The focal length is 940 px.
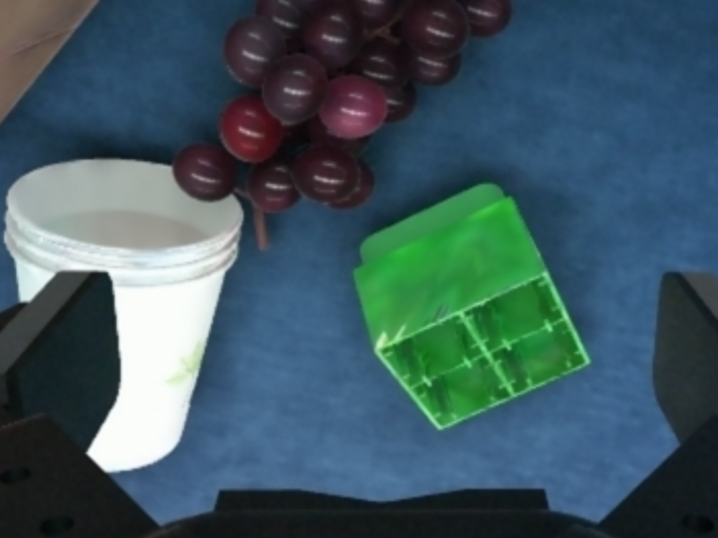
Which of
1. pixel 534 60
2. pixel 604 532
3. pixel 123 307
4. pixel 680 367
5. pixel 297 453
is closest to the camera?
pixel 604 532

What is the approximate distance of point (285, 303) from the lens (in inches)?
14.75

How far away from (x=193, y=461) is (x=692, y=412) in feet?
0.97

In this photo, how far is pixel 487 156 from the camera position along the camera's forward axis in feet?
1.16

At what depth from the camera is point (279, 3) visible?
12.23 inches

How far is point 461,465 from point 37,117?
0.21 metres

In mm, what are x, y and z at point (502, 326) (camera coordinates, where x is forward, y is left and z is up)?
(335, -51, -20)

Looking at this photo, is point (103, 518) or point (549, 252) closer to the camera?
point (103, 518)

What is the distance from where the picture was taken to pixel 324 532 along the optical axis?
8.4 centimetres

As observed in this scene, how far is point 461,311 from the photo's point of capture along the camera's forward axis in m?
0.31

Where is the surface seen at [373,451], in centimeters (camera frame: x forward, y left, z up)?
(39.1, -0.6, -7.4)

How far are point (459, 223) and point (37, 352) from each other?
0.22m

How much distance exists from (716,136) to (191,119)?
0.646 ft

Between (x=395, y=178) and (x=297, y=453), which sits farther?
(x=297, y=453)

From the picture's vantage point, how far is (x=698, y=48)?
13.23 inches

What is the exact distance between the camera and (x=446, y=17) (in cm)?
29.8

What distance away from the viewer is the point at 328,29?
308 millimetres
